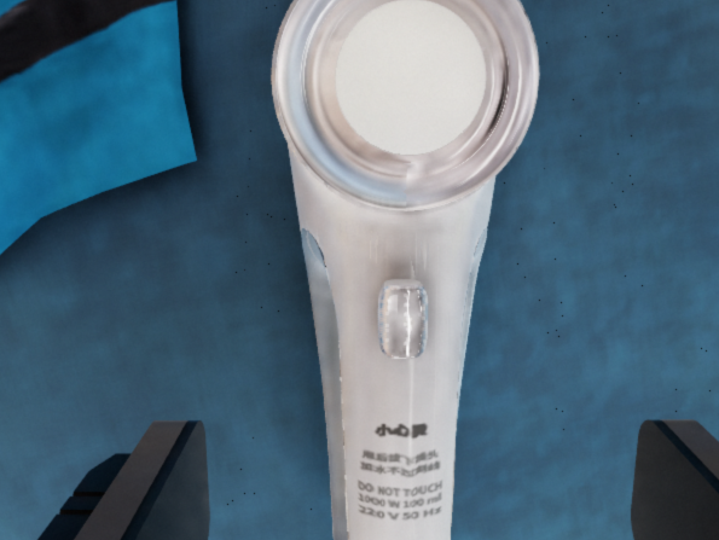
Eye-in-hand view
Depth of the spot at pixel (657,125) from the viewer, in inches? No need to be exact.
It's roughly 10in from the lens.

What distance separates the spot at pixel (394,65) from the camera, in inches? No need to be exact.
About 5in.

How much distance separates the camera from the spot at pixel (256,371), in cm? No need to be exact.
27cm from the camera.

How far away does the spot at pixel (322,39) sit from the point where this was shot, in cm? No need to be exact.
Its depth is about 14cm.

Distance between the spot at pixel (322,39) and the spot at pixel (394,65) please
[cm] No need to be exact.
2cm or so.

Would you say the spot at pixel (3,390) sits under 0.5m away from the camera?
yes

